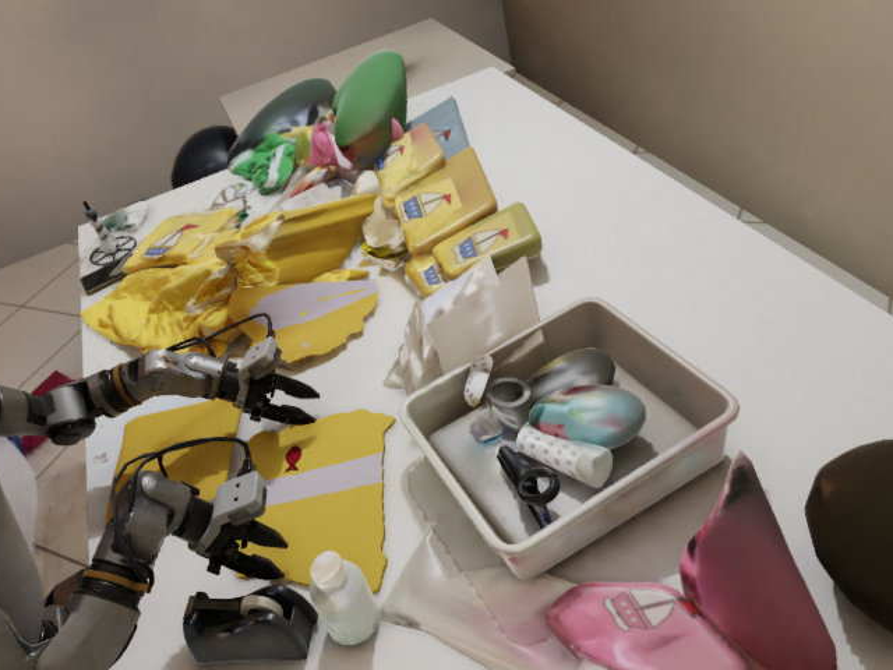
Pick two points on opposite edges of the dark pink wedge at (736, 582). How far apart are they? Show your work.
True span ≈ 10.8 cm
Opposite edges: (692, 603), (792, 557)
Span in pixels = √((792 − 692)² + (603 − 557)²) = 110 px
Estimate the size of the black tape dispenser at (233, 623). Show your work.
True span ≈ 14.8 cm
Opposite edges: (182, 625), (317, 621)
Span in pixels = √((317 − 182)² + (625 − 621)²) = 135 px
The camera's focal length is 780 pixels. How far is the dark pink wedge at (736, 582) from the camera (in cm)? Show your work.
Depth = focal length × true span ÷ span in pixels = 780 × 10.8 ÷ 110 = 76.6 cm
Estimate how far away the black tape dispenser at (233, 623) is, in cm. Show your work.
Depth = focal length × true span ÷ span in pixels = 780 × 14.8 ÷ 135 = 85.5 cm
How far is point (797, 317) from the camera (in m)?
1.09
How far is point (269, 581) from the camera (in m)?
0.96
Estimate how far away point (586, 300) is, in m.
1.09
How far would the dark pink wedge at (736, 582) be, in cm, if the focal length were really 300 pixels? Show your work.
Depth = focal length × true span ÷ span in pixels = 300 × 10.8 ÷ 110 = 29.5 cm
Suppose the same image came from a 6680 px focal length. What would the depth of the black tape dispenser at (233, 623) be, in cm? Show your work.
Depth = focal length × true span ÷ span in pixels = 6680 × 14.8 ÷ 135 = 732.3 cm
